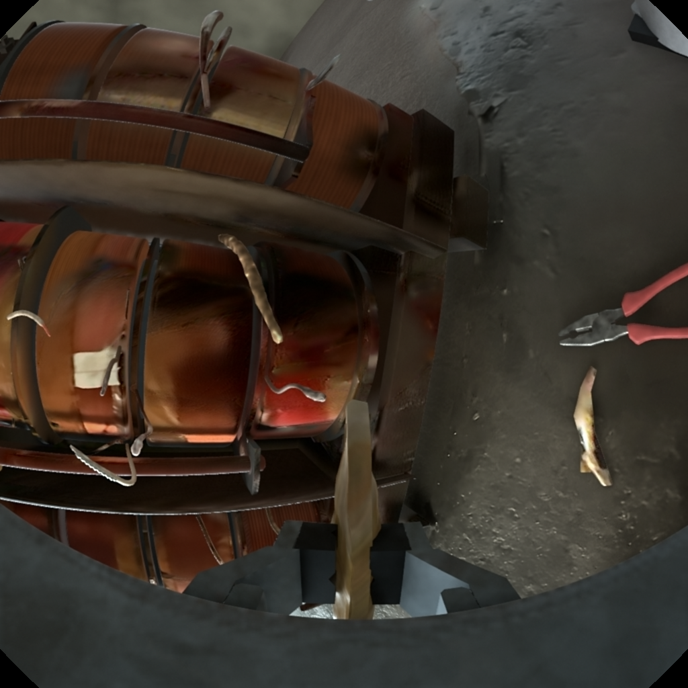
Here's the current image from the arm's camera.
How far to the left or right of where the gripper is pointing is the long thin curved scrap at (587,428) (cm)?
Right by 23.8 centimeters
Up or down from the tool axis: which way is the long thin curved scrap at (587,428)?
Down
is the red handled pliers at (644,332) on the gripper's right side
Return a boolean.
True
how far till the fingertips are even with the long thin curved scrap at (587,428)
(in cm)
Roughly 17.6 centimeters
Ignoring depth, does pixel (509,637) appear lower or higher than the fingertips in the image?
Lower
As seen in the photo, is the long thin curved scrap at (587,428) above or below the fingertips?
Above
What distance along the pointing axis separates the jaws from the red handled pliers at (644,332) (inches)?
Roughly 4.9 inches
